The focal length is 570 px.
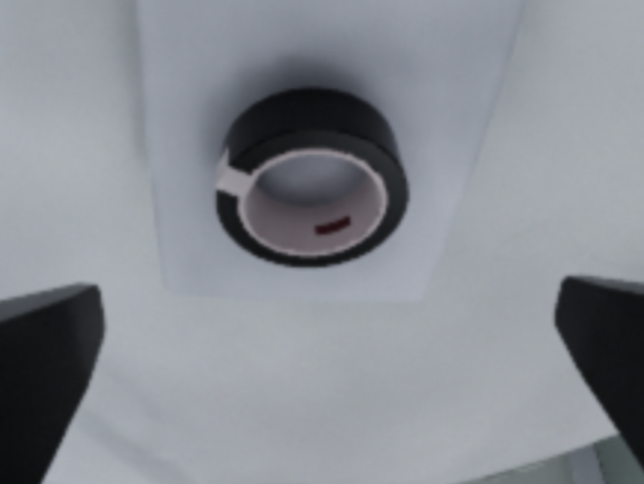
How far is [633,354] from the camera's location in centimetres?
8.2

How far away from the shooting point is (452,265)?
30.4 centimetres

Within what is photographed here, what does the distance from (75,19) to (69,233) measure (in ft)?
0.39

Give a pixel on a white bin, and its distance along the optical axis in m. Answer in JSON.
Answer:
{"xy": [378, 4], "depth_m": 0.135}

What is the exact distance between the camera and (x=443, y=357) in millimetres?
377

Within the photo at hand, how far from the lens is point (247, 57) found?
144 millimetres

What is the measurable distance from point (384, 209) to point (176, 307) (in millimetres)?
190

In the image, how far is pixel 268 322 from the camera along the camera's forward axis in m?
0.33

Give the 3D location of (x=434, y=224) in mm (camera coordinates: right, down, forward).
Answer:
(39, -6, 197)

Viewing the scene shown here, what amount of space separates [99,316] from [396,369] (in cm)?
30.8

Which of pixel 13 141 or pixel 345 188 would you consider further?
pixel 13 141

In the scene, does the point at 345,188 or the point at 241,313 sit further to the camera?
the point at 241,313

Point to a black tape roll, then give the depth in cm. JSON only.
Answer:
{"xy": [271, 135], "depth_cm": 14.1}

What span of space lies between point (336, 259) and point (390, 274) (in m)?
0.04

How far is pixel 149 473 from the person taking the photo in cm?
53.2

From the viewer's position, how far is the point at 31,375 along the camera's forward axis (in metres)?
0.07

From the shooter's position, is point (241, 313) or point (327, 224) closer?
point (327, 224)

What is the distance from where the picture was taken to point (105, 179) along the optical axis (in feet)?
0.80

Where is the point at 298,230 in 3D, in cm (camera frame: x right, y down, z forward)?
(-0.7, -0.4, 17.9)
